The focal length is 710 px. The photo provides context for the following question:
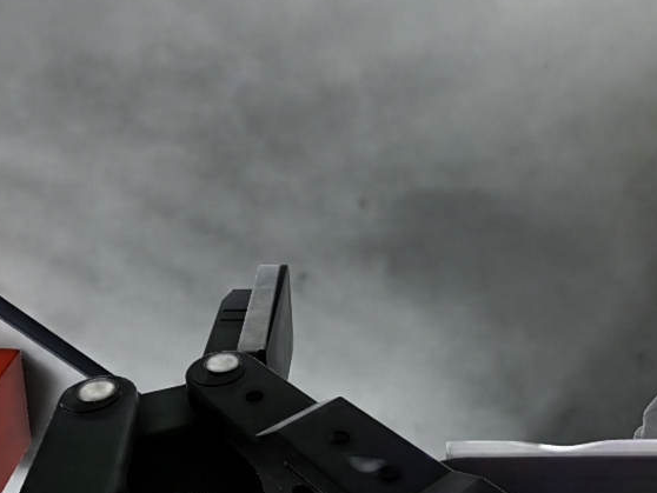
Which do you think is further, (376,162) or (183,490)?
(376,162)

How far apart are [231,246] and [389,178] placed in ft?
0.225

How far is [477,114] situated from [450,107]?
1.1 cm

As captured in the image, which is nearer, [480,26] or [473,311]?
[480,26]

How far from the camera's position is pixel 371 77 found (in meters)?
0.257

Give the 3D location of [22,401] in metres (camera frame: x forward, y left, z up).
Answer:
(0.309, 0.131, -0.067)

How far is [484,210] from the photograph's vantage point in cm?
27.8

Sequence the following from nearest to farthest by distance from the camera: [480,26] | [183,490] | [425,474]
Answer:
[425,474]
[183,490]
[480,26]

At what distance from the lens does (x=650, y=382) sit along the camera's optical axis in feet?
1.026

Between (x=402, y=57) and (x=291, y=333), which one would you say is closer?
(x=291, y=333)

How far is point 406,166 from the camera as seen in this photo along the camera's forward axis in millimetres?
271

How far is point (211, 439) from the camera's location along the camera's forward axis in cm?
11.2

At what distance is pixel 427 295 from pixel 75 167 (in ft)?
0.484

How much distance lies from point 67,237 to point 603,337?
0.745 feet

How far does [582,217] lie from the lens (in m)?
0.279

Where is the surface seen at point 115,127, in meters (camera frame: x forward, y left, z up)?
(0.264, 0.078, 0.044)

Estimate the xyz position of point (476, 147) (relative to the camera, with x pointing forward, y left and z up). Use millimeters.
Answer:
(268, -56, 38)

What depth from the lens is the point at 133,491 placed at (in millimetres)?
111

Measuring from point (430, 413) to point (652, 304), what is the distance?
4.25 inches

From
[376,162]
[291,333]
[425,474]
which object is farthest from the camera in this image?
[376,162]

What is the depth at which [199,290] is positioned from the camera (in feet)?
0.959

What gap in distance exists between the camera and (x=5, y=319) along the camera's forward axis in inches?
11.80

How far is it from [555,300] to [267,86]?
0.148 meters
